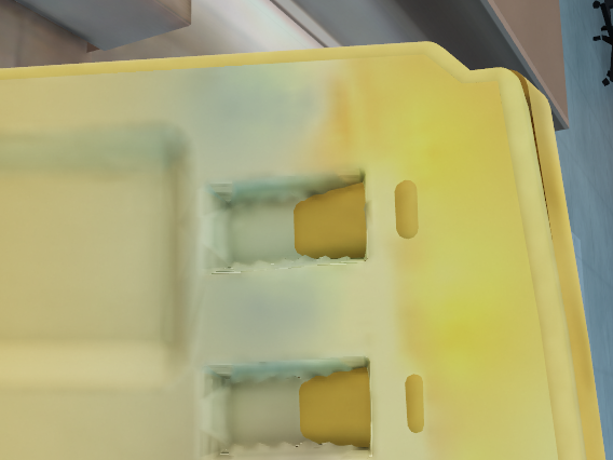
| shallower of point [493, 181] and point [243, 9] | point [493, 181] |
| point [493, 181] to point [477, 99] dist | 0.007 m |
| point [564, 404] depth | 0.062 m |
